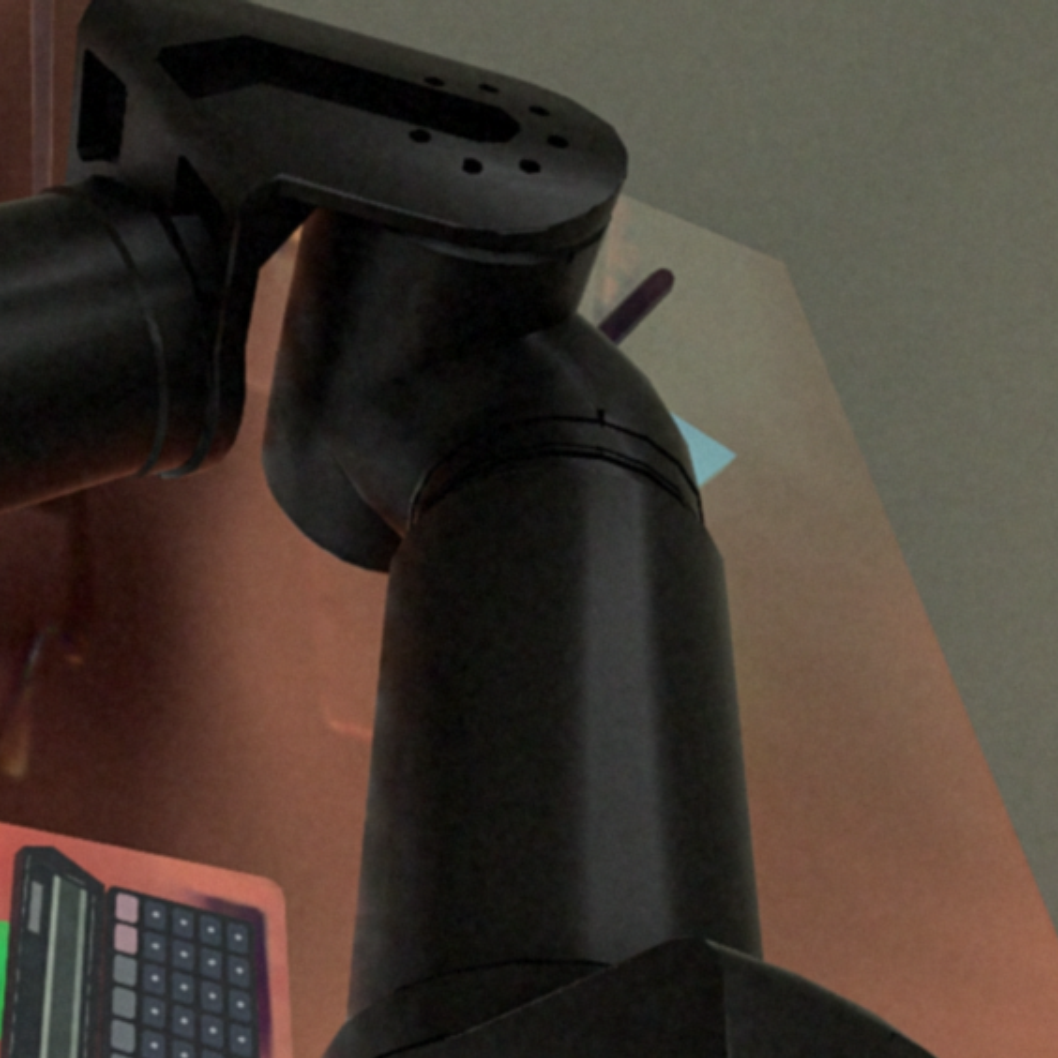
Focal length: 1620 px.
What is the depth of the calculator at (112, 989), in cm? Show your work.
True size ≈ 21.2 cm
Edge pixels: (6, 958), (258, 1032)
Size in the image = √((258 - 6)² + (1032 - 958)²) = 263 px
Depth = focal length · true size / size in the image = 1620 · 21.2 / 263 = 130.6 cm
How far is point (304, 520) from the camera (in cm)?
46.3
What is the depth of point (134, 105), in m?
0.397
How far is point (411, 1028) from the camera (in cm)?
28.5
